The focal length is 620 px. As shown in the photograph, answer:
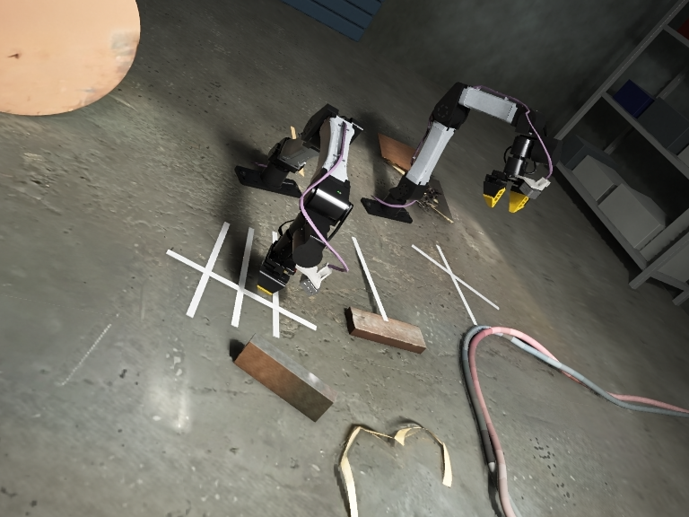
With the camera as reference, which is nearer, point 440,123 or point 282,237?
point 282,237

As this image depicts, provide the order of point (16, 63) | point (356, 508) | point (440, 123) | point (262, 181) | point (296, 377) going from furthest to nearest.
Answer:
point (440, 123) → point (262, 181) → point (16, 63) → point (296, 377) → point (356, 508)

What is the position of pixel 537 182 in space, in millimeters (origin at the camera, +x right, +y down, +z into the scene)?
(517, -202, 1647)

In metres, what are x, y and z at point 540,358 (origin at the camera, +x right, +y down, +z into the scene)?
(0.584, 0.298, 1.837)

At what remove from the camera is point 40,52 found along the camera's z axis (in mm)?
1228

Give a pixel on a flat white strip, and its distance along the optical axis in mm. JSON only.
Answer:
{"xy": [287, 313], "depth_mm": 1334}

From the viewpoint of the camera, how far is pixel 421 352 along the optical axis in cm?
151.4

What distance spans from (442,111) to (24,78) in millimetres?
1084

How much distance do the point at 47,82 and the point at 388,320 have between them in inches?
36.24

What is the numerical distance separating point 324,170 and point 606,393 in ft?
4.092

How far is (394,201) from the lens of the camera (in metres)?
1.939

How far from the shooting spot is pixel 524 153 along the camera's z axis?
1.663m

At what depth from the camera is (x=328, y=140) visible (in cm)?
125.2

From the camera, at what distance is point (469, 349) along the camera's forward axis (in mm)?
1639

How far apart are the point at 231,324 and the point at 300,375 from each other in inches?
7.46

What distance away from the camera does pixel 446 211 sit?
2.278 meters

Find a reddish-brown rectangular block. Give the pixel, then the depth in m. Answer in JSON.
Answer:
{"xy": [371, 323], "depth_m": 1.447}

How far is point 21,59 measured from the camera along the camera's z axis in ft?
4.005

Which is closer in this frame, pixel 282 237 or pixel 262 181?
pixel 282 237
